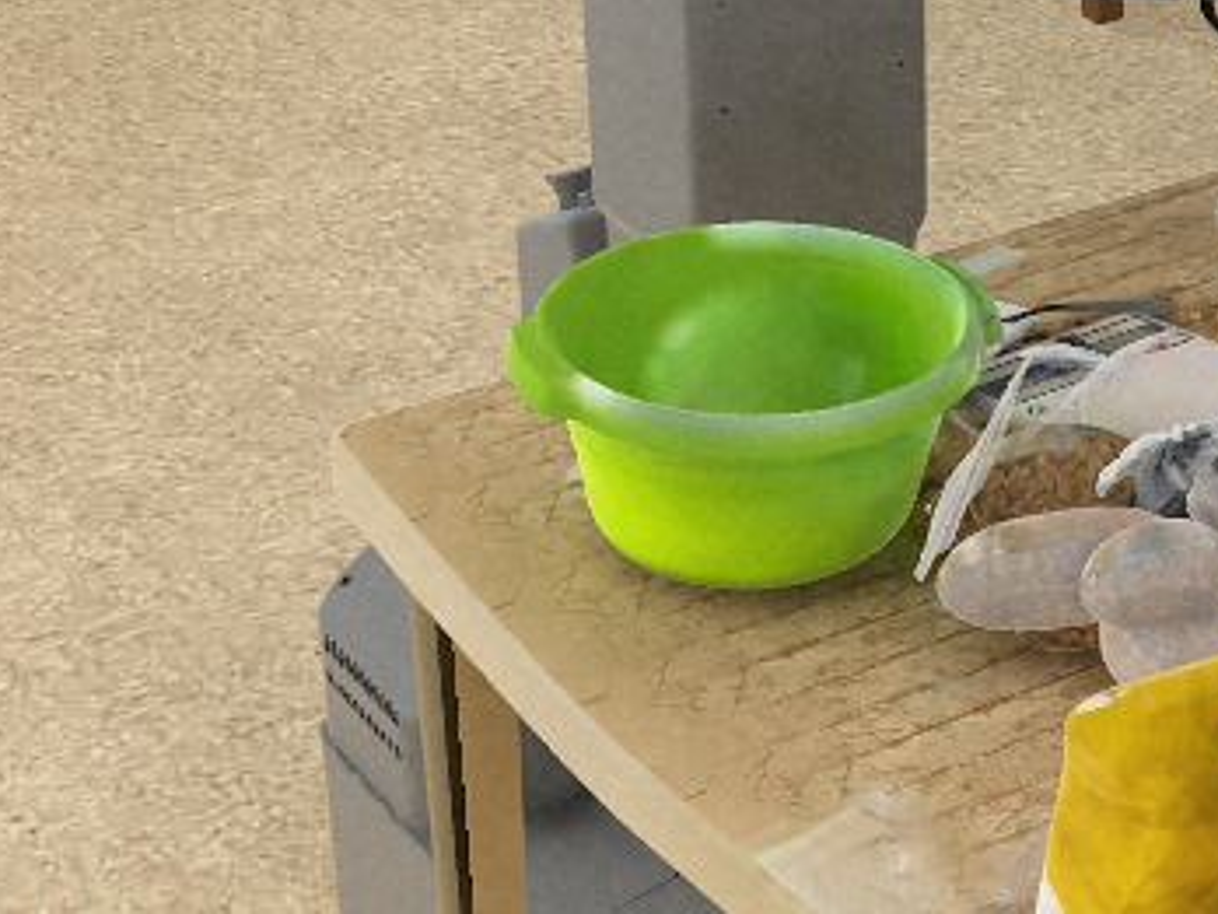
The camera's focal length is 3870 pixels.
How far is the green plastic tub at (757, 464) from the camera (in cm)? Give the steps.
Real span ≈ 23.6 cm
Edges: (529, 406), (951, 406)
Span in pixels = 951 - 529 = 422 px
Distance from the camera = focal length · real span / span in pixels = 3870 · 23.6 / 422 = 216.4 cm
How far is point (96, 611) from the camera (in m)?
3.573
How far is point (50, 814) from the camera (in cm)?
329.2
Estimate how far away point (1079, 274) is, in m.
2.568
